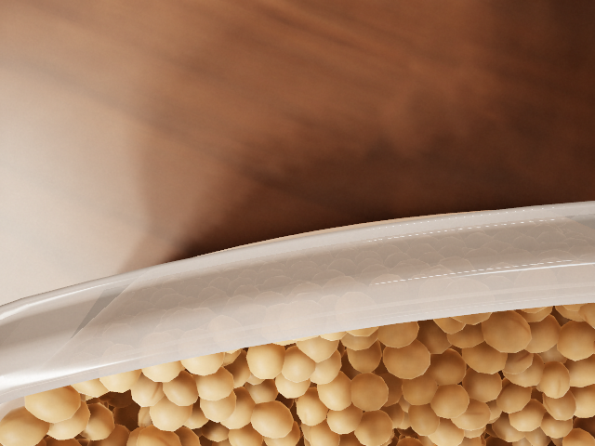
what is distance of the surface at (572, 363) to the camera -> Roughly 11.7 centimeters
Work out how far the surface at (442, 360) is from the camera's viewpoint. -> Roughly 11.6 centimeters
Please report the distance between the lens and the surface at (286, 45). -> Roughly 14.1 centimeters
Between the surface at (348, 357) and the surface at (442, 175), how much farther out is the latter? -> Roughly 3.3 centimeters
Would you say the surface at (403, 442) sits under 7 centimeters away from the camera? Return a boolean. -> False
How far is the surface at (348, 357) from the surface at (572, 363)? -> Roughly 4.1 centimeters
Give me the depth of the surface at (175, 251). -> Roughly 15.7 centimeters
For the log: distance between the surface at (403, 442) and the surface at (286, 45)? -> Roughly 8.8 centimeters
